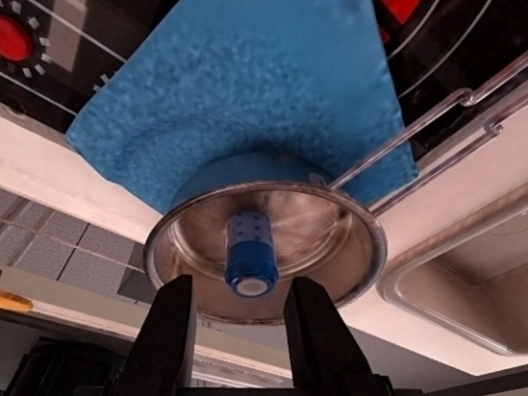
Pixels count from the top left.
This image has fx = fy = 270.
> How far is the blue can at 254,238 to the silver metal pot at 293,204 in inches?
1
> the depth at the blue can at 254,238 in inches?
4
